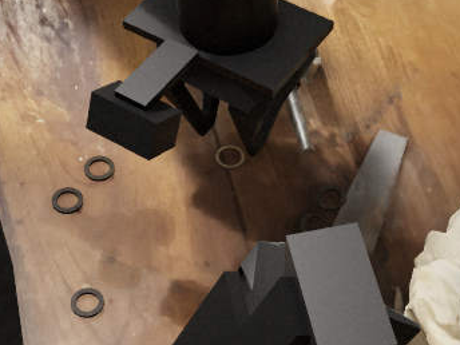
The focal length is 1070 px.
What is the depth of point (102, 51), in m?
0.76
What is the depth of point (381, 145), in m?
0.72
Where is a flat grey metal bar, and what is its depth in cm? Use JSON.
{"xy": [377, 174], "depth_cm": 70.2}
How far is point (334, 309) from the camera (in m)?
0.30
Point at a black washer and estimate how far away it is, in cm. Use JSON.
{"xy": [102, 302], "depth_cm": 63.6}
